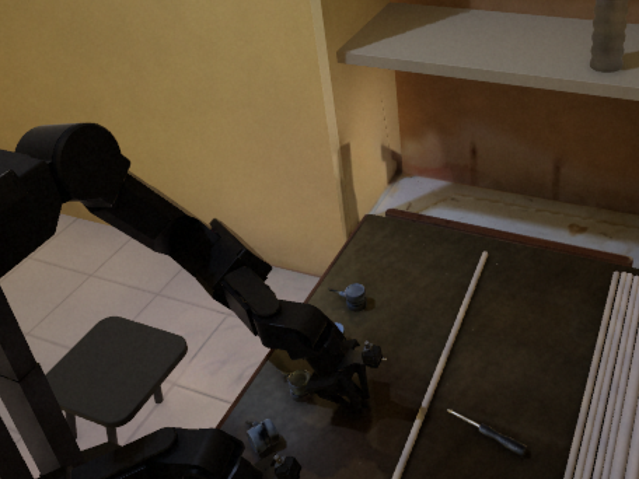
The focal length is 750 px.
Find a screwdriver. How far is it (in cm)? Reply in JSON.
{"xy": [500, 439], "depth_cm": 119.5}
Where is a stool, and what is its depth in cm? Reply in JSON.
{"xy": [124, 350], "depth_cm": 213.8}
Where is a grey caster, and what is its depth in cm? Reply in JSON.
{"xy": [265, 439], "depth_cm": 120.6}
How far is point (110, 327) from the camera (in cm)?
222.3
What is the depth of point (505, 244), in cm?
161.4
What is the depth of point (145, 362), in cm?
209.7
